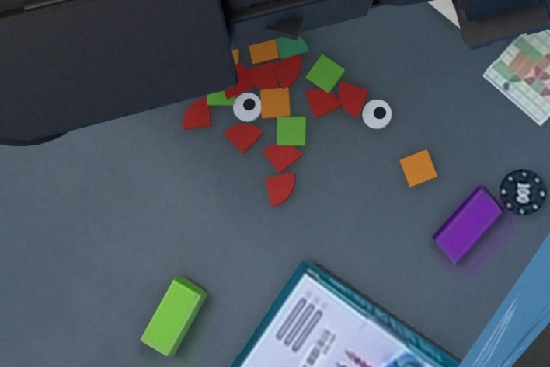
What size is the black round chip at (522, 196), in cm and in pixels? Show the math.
Actual span ≈ 3.9 cm
Endpoints: (522, 168), (522, 215)
Apparent span = 215 - 168 = 47 px
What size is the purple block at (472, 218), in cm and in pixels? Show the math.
Actual span ≈ 5.9 cm
Endpoints: (443, 251), (491, 198)
Apparent span = √((491 - 443)² + (251 - 198)²) = 72 px
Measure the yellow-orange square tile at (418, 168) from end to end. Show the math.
Actual span ≈ 2.6 cm
Endpoints: (413, 154), (424, 182)
Apparent span = √((424 - 413)² + (182 - 154)²) = 30 px
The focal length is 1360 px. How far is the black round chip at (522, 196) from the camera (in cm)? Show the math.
Distance = focal length · actual span / apparent span = 1360 · 3.9 / 47 = 112.9 cm
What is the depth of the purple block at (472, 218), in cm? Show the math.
Distance = focal length · actual span / apparent span = 1360 · 5.9 / 72 = 111.4 cm
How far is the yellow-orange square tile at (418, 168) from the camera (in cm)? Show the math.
Distance = focal length · actual span / apparent span = 1360 · 2.6 / 30 = 117.9 cm
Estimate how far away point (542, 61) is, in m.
1.15
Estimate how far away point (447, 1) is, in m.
1.17
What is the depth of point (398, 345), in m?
1.10
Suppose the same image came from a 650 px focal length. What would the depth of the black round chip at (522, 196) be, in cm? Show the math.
Distance = focal length · actual span / apparent span = 650 · 3.9 / 47 = 53.9 cm
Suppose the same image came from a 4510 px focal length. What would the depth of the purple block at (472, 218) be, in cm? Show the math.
Distance = focal length · actual span / apparent span = 4510 · 5.9 / 72 = 369.6 cm
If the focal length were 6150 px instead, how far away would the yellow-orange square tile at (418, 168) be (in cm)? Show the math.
Distance = focal length · actual span / apparent span = 6150 · 2.6 / 30 = 533.0 cm
